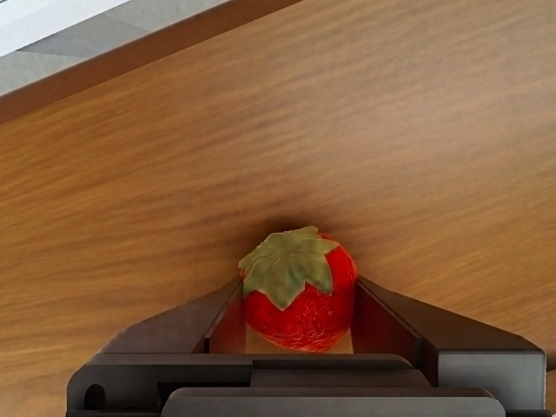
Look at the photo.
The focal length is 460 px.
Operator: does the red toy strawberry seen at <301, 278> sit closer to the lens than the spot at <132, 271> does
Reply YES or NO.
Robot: YES
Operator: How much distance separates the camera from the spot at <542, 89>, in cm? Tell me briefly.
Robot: 15.8cm from the camera.
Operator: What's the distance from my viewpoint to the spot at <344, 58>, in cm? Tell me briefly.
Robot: The spot at <344, 58> sits about 15.5cm away.
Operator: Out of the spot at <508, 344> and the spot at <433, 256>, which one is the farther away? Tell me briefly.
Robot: The spot at <433, 256> is deeper.
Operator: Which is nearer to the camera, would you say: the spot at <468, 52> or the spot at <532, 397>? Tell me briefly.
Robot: The nearer one is the spot at <532, 397>.
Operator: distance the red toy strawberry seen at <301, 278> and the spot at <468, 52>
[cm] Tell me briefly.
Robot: Roughly 9.5cm.
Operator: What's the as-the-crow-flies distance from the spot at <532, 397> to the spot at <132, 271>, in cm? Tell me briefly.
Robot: About 13.8cm.
